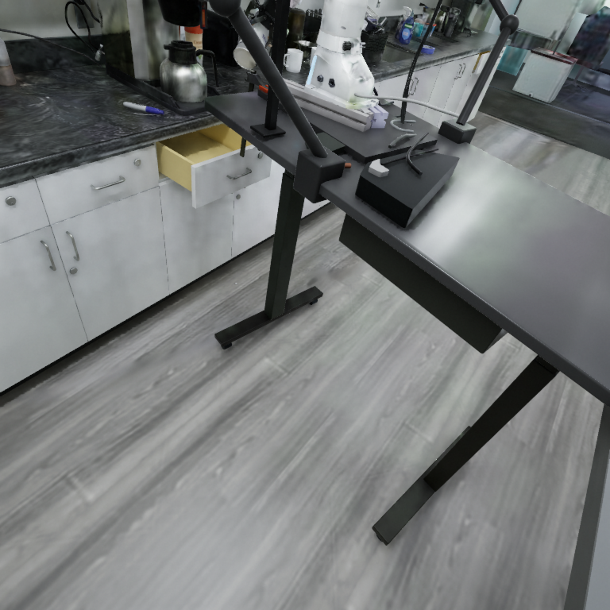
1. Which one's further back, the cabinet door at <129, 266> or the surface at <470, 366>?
The surface at <470, 366>
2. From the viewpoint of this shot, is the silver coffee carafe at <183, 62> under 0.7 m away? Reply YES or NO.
NO
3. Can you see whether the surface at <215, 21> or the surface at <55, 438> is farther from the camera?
The surface at <215, 21>
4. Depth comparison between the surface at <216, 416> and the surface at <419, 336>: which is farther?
The surface at <419, 336>
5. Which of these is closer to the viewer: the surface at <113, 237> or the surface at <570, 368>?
The surface at <570, 368>
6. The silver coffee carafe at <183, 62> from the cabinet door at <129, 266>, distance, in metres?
0.76 m
